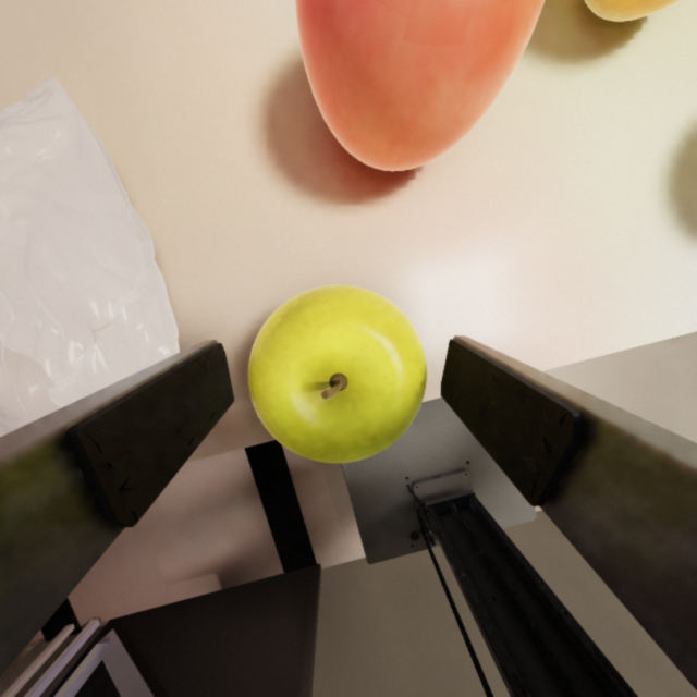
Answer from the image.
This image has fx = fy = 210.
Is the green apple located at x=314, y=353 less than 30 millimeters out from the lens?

No.

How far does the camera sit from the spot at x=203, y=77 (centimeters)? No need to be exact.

Approx. 10 centimeters.

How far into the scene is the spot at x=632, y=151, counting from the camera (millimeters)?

Approx. 112 millimeters.

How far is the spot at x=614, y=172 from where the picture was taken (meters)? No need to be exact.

Approx. 0.11 meters.

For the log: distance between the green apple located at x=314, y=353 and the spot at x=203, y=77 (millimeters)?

Approx. 149 millimeters.

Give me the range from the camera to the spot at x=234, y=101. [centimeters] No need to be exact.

Approx. 10 centimeters.

